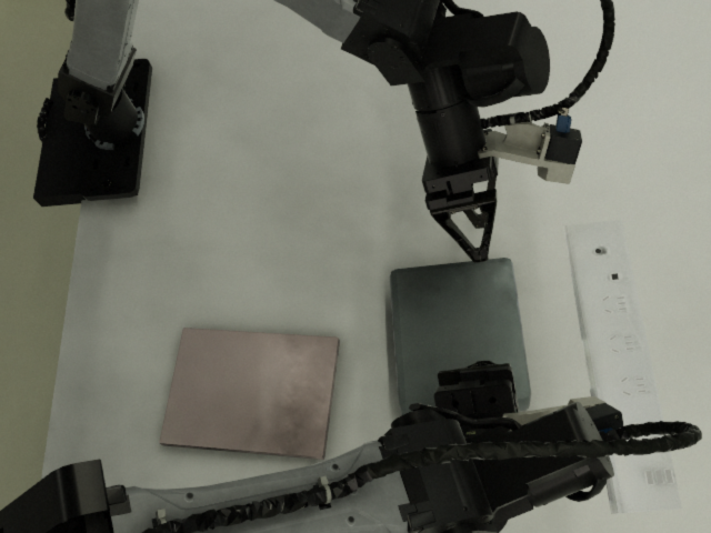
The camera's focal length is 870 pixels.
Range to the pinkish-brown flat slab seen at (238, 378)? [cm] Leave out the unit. 92.1
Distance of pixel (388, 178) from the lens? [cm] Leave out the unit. 101.3
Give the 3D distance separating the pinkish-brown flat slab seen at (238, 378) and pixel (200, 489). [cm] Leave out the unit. 42.7
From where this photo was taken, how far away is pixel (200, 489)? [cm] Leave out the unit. 49.5
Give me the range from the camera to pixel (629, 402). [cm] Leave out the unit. 86.3
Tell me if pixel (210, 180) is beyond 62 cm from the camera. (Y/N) Y.
